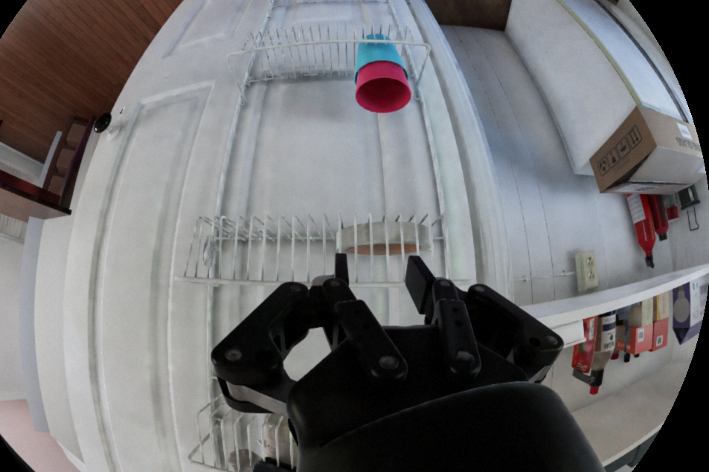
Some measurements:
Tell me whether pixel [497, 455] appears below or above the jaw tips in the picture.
In the picture, pixel [497, 455] is below the jaw tips.
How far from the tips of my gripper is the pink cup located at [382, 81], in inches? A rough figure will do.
13 inches away.
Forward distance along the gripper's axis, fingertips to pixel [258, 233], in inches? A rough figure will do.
Pixel [258, 233]: 7 inches.
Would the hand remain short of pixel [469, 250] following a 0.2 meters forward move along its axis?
No.
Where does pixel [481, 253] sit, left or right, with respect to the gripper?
Confirmed: right.
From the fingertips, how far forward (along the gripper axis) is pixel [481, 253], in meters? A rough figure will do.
0.19 meters forward.
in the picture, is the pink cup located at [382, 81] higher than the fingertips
Yes.
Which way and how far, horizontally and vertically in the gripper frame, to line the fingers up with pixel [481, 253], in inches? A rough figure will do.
The gripper should go 8 inches right and 3 inches down.
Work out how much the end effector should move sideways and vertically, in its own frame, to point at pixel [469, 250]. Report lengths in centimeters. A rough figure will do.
To line the gripper up with pixel [469, 250] in its own frame, it should move 16 centimeters right and 5 centimeters down.
